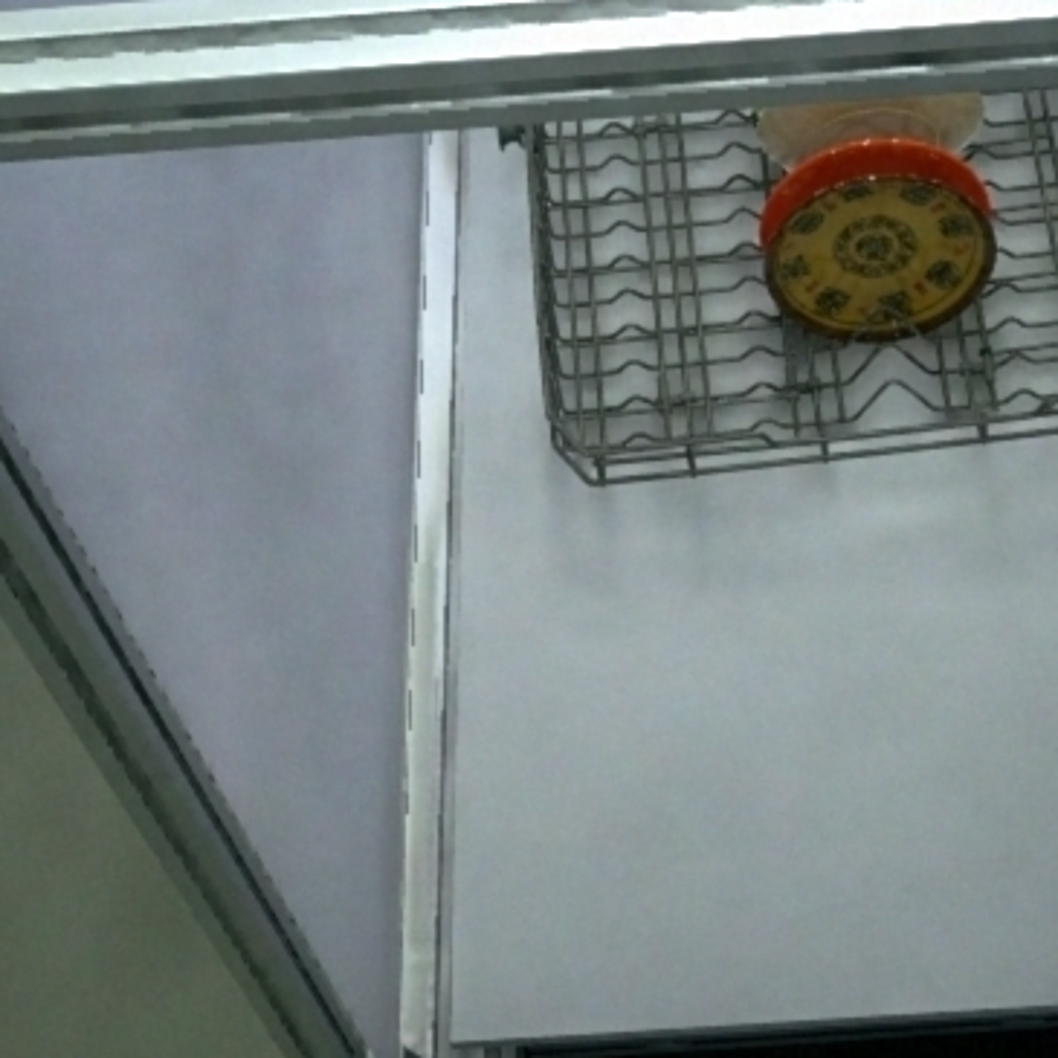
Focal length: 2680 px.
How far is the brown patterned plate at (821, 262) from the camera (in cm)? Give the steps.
Real span: about 15.2 cm
Edge pixels: (762, 267), (996, 243)
Span in the image = sqrt((996 - 762)^2 + (267 - 243)^2) = 235 px
Distance from the camera = focal length * real span / span in the image = 2680 * 15.2 / 235 = 173.3 cm
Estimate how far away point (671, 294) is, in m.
1.818
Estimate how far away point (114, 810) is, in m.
2.492
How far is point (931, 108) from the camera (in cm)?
176.0
